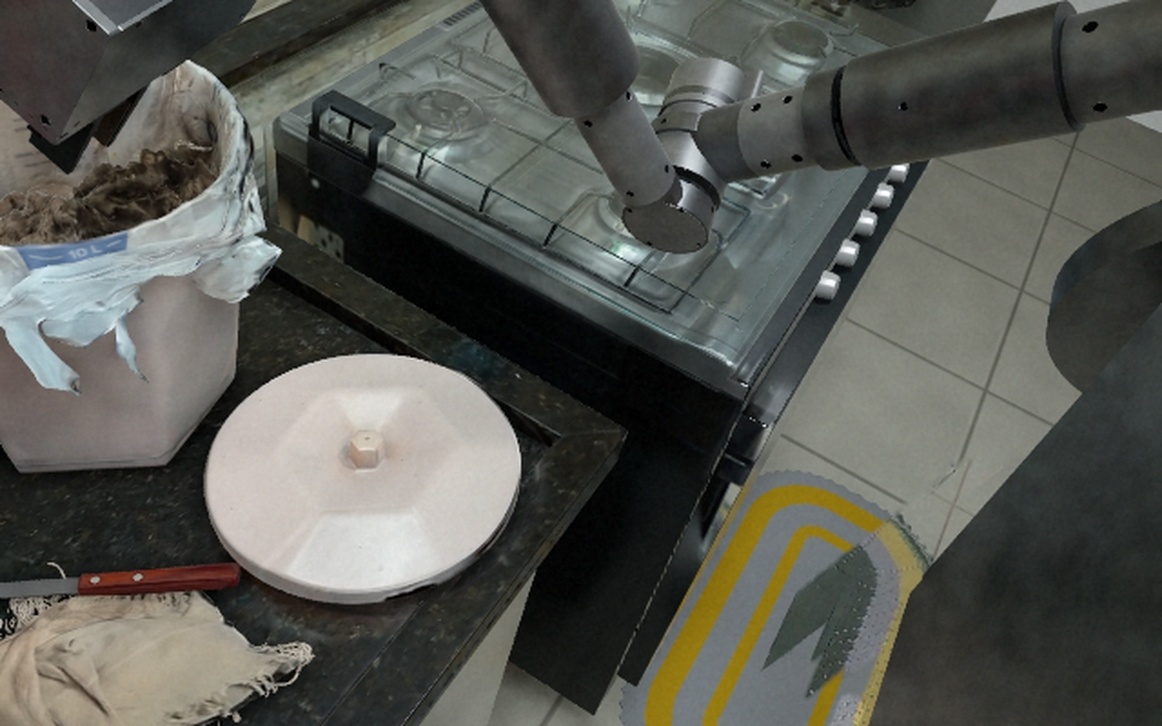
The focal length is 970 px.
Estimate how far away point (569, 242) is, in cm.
97.9
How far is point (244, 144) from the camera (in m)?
0.600
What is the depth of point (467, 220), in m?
0.965
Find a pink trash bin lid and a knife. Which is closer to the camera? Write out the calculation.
Pink trash bin lid: pixel (405, 460), depth ≈ 69.8 cm
Knife: pixel (144, 583), depth ≈ 61.8 cm
Comparison: 61.8 < 69.8
Closer to the camera: knife
